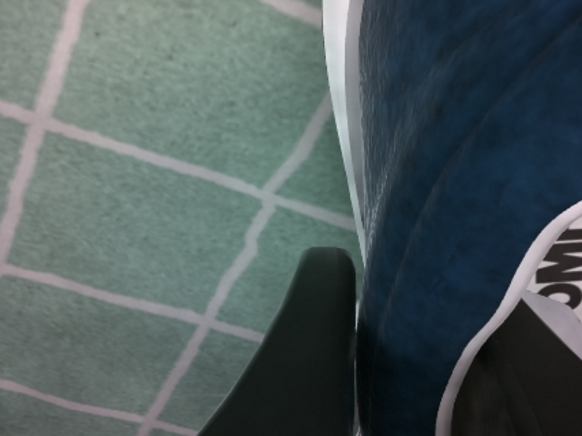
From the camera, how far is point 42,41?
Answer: 0.146m.
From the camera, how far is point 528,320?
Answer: 0.085m.
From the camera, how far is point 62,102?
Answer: 0.154m.
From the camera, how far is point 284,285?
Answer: 0.185m.
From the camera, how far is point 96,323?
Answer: 0.190m.
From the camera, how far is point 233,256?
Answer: 0.179m.
